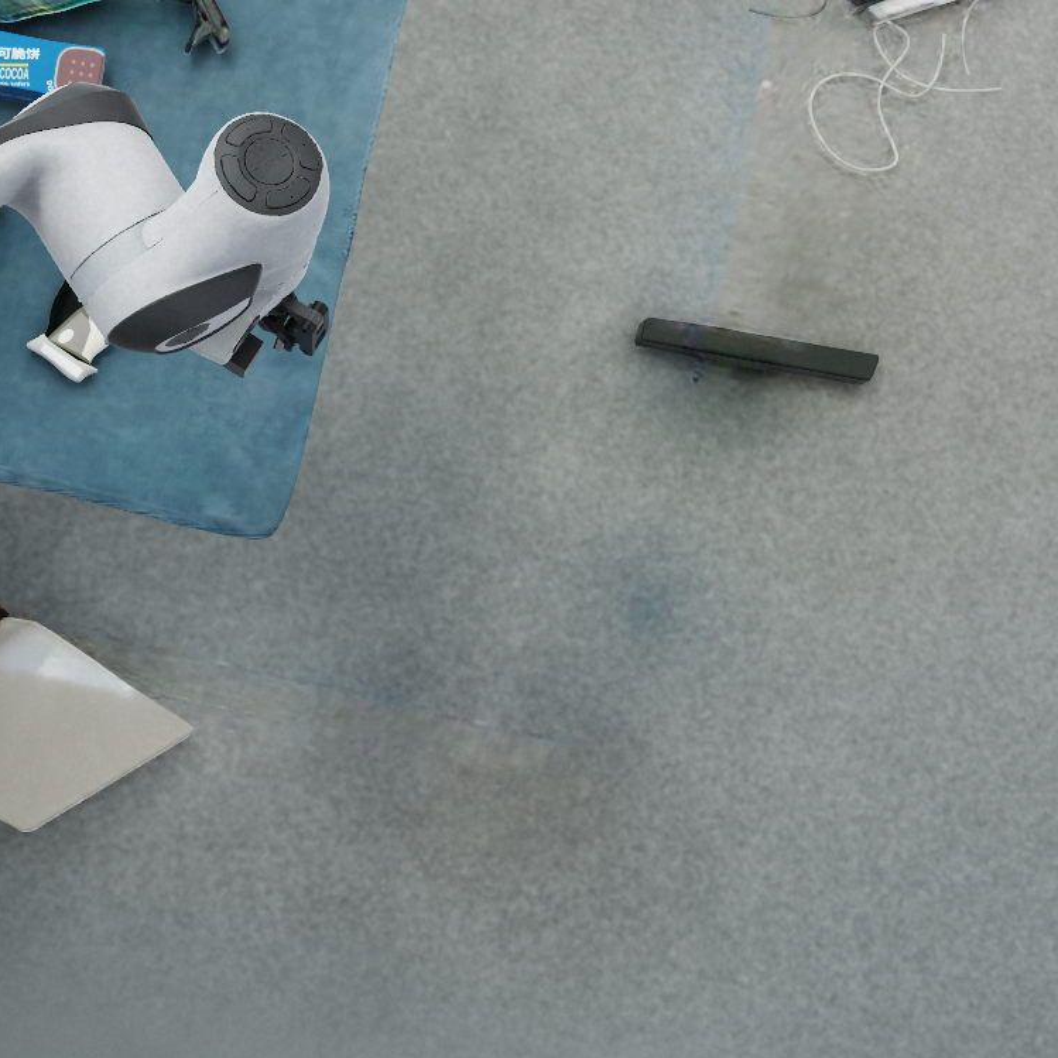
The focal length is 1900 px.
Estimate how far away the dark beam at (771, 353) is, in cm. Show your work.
Actual size ≈ 33.2 cm
Opposite edges: (637, 330), (874, 371)
Size in the image = √((874 - 637)² + (371 - 330)²) = 241 px
Distance from the camera = focal length × actual size / size in the image = 1900 × 33.2 / 241 = 261.7 cm
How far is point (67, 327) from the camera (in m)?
1.742
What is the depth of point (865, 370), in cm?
257.6
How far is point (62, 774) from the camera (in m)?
2.311
